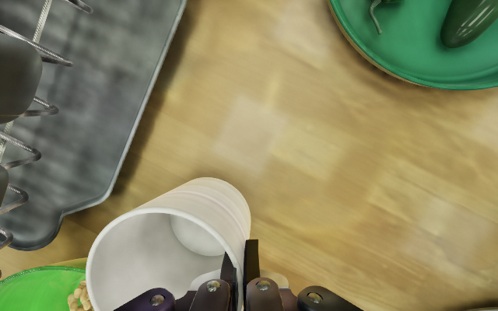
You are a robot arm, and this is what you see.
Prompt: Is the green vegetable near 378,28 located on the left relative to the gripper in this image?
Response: No

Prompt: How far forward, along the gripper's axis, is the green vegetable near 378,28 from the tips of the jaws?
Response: 4.8 centimeters along the approach axis.

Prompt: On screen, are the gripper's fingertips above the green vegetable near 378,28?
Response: No.

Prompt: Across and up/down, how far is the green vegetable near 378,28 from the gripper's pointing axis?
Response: The gripper should go 8.9 centimeters to the right and 13.4 centimeters up.

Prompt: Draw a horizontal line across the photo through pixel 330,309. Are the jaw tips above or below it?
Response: The jaw tips appear above pixel 330,309 in the photo.

